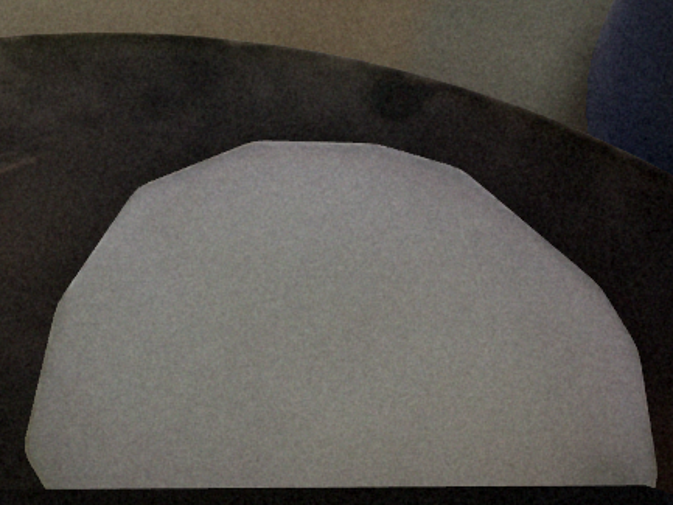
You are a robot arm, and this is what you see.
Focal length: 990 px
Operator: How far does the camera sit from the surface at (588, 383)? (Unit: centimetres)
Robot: 9.7 cm
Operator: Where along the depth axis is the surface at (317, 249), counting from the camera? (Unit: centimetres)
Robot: 10.1 cm
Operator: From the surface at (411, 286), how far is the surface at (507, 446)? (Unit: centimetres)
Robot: 1.8 cm
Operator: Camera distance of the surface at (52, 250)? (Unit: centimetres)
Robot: 14.4 cm
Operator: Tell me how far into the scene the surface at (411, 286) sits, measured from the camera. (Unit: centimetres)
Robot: 10.0 cm
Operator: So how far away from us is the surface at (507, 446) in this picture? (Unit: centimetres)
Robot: 9.4 cm
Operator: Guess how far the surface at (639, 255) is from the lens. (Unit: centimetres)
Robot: 14.5 cm
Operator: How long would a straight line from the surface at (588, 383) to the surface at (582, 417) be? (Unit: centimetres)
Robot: 0.4 cm
